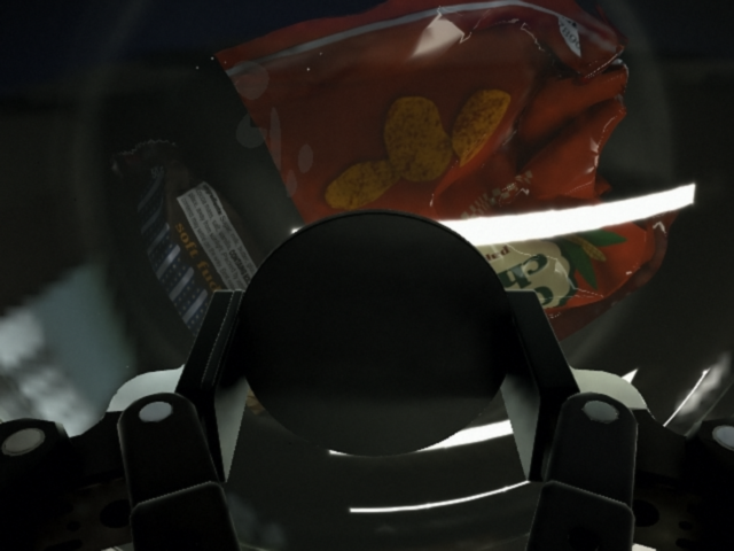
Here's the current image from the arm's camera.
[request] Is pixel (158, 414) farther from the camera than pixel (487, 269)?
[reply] No
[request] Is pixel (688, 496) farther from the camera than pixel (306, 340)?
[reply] No
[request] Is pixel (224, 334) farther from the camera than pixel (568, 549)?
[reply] Yes
